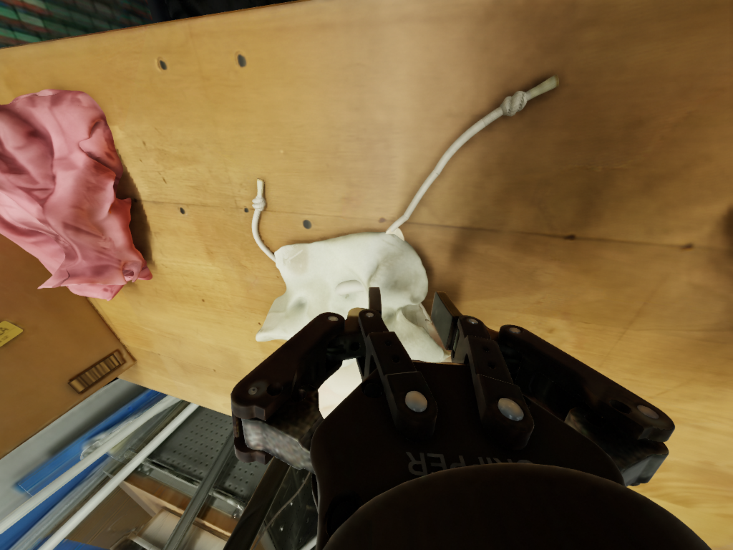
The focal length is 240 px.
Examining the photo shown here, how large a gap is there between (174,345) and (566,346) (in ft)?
1.90

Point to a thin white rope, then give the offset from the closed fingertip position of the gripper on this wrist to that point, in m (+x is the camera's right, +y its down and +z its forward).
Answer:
(509, 104), offset (0.061, -0.126, -0.021)

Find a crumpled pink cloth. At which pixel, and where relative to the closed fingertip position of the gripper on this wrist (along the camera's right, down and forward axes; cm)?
[81, 211], offset (-31.5, -8.4, 7.1)

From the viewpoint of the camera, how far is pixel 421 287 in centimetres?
20.6

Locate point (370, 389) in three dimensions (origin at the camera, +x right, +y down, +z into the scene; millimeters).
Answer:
(1, 39, 80)

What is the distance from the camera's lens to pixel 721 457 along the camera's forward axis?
22.9 cm

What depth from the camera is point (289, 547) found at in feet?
4.18

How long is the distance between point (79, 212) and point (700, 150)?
1.617 ft

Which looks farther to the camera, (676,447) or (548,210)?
(676,447)

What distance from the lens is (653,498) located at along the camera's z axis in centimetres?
27.9

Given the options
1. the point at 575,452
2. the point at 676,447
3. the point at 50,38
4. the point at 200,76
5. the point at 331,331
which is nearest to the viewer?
the point at 575,452

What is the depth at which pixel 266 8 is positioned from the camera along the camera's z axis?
164mm

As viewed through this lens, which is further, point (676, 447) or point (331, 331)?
point (676, 447)

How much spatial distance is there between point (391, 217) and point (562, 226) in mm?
129

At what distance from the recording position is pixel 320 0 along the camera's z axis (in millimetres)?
155

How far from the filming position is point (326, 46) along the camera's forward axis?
0.17 meters

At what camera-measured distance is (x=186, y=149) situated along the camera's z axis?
0.23 m

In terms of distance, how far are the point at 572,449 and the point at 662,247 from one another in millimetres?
192

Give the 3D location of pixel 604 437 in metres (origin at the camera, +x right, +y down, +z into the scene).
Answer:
(0.074, 0.050, 0.074)
